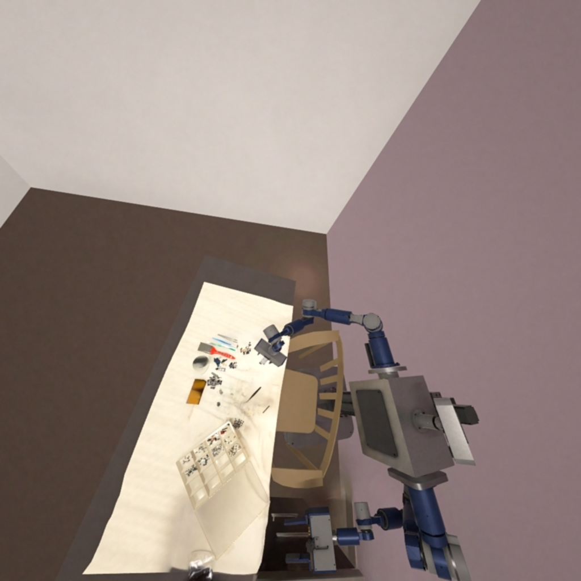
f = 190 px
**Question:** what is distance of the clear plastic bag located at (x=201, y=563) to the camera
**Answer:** 71.8 centimetres

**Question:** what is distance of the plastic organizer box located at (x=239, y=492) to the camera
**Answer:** 83.4 centimetres

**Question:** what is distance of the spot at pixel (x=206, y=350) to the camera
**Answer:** 104.6 centimetres

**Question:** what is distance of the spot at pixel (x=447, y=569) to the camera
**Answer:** 56.1 centimetres

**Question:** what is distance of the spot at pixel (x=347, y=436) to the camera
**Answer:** 148.6 centimetres

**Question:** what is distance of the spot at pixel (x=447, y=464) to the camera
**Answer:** 64.4 centimetres

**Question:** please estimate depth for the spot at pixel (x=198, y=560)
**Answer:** 72.1 centimetres

